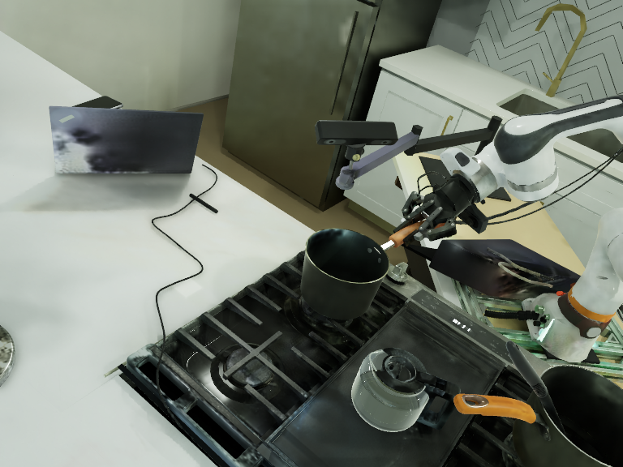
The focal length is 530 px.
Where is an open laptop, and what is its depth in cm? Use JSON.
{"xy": [168, 134], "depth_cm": 125.5}
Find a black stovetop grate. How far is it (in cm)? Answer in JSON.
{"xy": [211, 322], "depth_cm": 97.8}
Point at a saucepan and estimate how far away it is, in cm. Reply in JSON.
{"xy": [337, 291], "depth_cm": 99.0}
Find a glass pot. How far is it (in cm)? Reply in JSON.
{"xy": [396, 381], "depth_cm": 83.7}
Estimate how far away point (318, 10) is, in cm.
250.6
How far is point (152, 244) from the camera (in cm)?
115.2
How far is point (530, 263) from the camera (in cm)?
150.7
